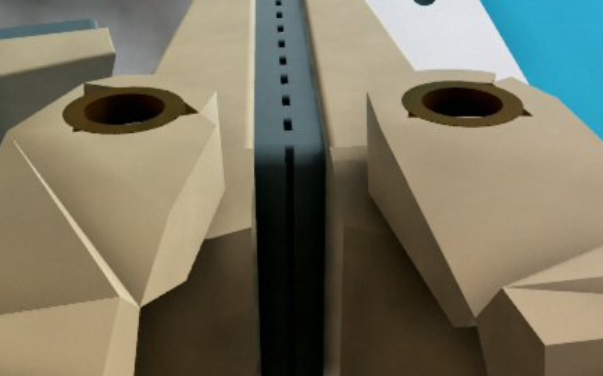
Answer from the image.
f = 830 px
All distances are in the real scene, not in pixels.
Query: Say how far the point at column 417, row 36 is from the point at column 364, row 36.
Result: 7.0 cm
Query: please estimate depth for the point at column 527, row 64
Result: 14.0 cm
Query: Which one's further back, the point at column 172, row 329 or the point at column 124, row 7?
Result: The point at column 124, row 7
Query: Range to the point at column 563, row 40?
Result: 14.2 cm
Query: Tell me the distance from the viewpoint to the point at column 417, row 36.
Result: 13.6 cm
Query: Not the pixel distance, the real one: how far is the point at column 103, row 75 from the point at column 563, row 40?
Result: 7.8 cm
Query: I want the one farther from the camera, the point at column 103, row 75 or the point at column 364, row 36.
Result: The point at column 103, row 75
